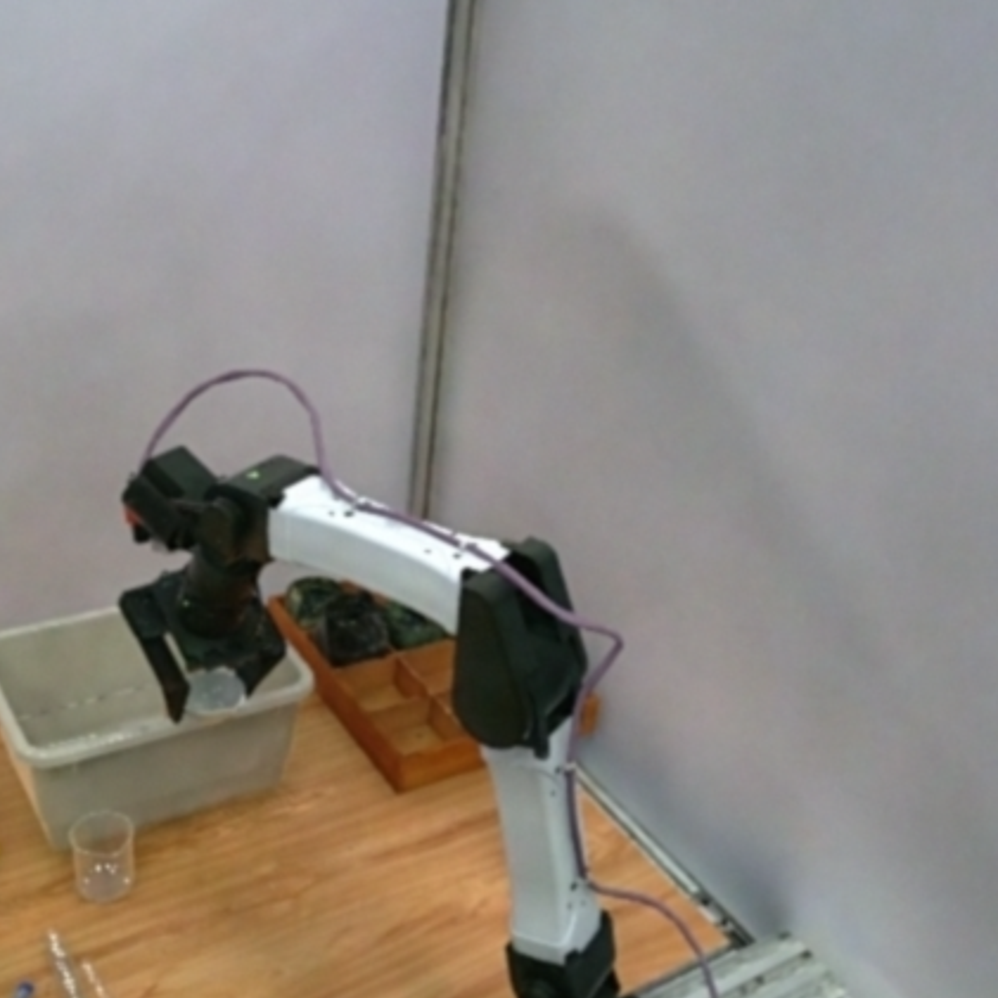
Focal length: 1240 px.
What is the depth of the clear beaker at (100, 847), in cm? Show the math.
Real span: about 8.2 cm
Endpoints: (99, 813), (104, 902)
Span in pixels = sqrt((104 - 99)^2 + (902 - 813)^2) = 89 px
Distance = focal length * real span / span in pixels = 1240 * 8.2 / 89 = 114.2 cm
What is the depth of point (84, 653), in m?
1.316
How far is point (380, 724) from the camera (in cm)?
140.0
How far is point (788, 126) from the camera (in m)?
1.046
